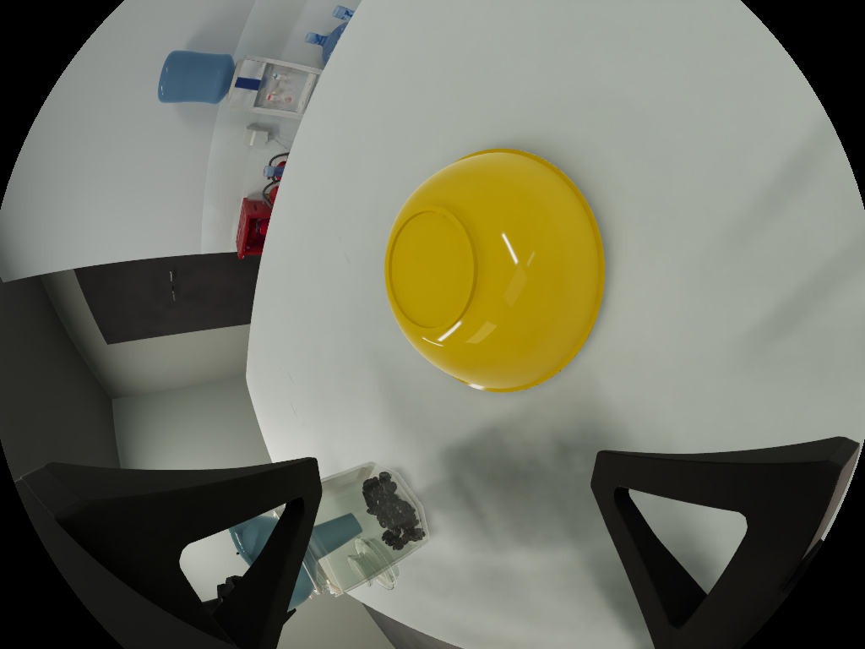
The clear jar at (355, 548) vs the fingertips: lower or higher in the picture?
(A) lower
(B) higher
A
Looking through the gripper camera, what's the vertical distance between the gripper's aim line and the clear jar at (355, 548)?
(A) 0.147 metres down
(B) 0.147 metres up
A
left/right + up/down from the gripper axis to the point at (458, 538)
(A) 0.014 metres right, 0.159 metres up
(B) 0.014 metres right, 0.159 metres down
B
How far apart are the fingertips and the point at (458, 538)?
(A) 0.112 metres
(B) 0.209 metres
B
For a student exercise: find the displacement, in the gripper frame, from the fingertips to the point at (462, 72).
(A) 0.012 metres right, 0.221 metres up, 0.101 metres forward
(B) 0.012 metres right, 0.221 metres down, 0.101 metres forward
A
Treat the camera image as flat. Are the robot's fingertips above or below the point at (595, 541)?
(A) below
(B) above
B
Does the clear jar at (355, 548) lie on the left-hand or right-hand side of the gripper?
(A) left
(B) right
A
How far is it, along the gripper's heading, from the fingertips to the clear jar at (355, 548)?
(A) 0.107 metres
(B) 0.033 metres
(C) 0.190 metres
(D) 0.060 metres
A
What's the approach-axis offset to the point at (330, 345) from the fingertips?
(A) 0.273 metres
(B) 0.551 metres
A
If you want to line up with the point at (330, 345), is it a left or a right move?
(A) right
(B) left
B
